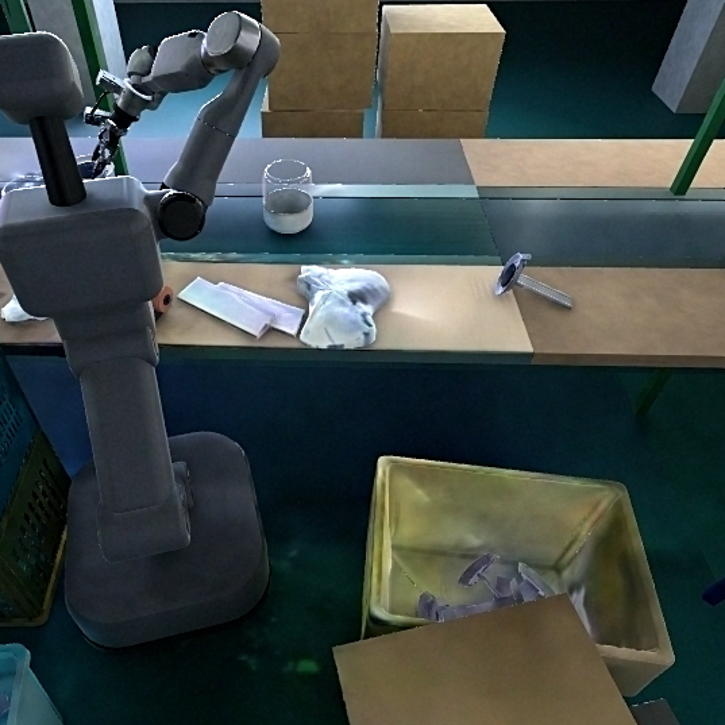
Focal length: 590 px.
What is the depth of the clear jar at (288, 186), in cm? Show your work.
Physical span ≈ 24.3 cm
Edges: (288, 159), (288, 233)
Apparent span = 233 − 159 = 74 px
Depth = focal length × physical span ÷ apparent span = 590 × 24.3 ÷ 74 = 193.7 cm
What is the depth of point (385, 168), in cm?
225.2
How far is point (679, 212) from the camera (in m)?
2.019
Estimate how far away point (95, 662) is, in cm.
171.2
